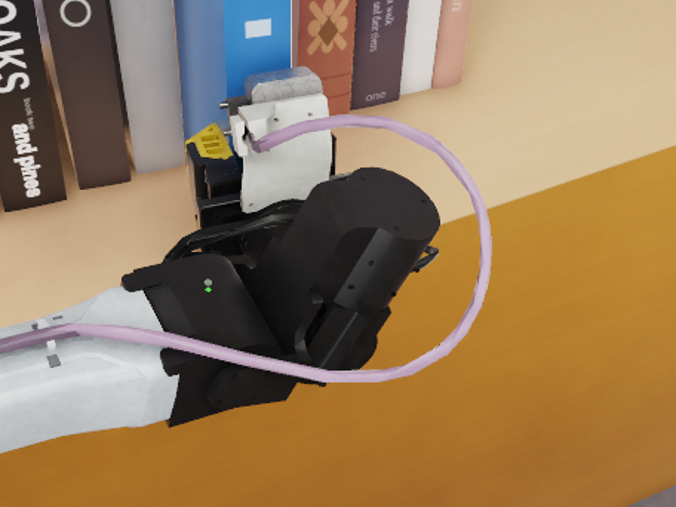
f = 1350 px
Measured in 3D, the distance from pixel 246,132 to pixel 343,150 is 32.5 centimeters.
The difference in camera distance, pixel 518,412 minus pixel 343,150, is 30.5 centimeters.
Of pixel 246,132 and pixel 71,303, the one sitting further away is pixel 71,303.
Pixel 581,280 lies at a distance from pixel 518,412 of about 22.2 centimeters.
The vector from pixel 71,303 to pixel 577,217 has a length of 42.4 centimeters.
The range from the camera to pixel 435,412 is 131.3 centimeters.
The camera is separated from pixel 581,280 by 123.2 centimeters.
